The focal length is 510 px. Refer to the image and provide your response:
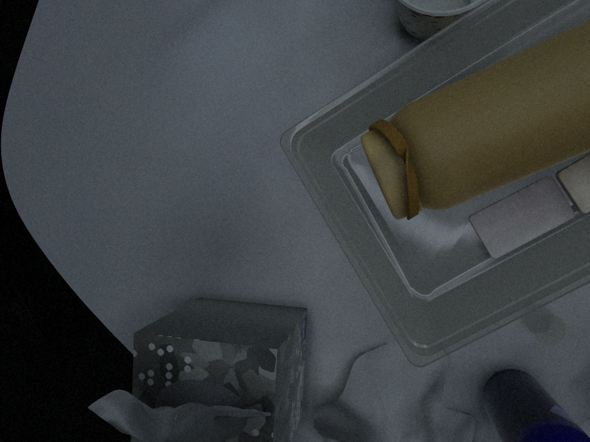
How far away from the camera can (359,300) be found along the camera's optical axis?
18.86 inches

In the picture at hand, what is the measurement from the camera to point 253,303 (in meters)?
0.49

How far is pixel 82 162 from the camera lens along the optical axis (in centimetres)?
52.4

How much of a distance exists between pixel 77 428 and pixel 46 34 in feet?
3.82

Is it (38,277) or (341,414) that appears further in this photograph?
(38,277)

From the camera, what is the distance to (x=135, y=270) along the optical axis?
52.0 centimetres

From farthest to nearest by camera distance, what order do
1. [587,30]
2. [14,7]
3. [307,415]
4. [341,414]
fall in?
[14,7], [307,415], [341,414], [587,30]

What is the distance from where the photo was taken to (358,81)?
46.7 cm

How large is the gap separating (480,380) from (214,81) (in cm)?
37.0

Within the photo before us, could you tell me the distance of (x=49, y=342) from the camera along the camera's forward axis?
1284 millimetres

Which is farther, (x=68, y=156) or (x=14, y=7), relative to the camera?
(x=14, y=7)

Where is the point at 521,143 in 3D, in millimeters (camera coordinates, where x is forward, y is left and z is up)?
(362, -159, 54)

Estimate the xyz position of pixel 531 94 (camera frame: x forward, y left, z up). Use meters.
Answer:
(0.356, -0.163, 0.087)

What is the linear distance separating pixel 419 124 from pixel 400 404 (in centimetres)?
25.8

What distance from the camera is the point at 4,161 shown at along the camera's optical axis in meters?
0.54

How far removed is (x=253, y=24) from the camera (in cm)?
48.2

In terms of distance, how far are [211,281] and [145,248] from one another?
0.08m
